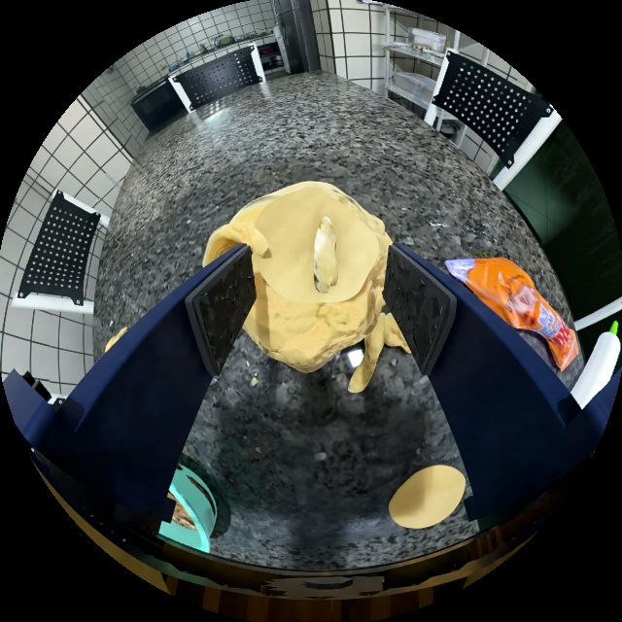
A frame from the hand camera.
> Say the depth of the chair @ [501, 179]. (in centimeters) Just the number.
26.6
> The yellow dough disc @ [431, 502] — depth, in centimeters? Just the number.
12.1
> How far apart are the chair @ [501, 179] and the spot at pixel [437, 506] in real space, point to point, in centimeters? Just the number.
54.7
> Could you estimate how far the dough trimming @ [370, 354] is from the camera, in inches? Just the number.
6.3
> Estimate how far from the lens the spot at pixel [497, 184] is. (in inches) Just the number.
11.1
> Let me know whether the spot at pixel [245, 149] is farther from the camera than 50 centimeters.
nope
